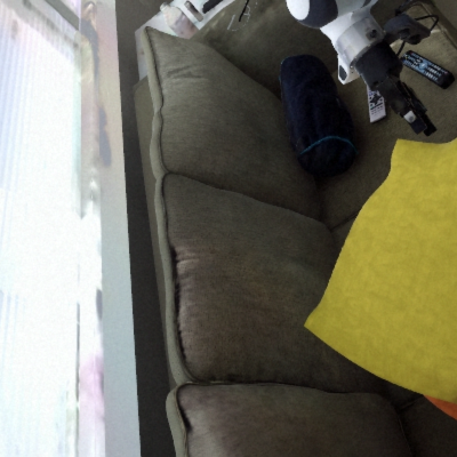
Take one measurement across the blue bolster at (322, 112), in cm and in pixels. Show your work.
Physical span ~ 18.3 cm
Opposite edges: (285, 122), (348, 107)
Span in pixels = sqrt((348 - 285)**2 + (122 - 107)**2) = 65 px
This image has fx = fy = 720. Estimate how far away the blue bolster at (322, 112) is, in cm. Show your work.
Distance = focal length * physical span / span in pixels = 720 * 18.3 / 65 = 202.7 cm
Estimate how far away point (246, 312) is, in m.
1.43
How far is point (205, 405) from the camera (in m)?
1.25
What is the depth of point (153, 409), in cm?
178.0
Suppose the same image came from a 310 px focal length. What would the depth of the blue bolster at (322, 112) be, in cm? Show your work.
Distance = focal length * physical span / span in pixels = 310 * 18.3 / 65 = 87.3 cm
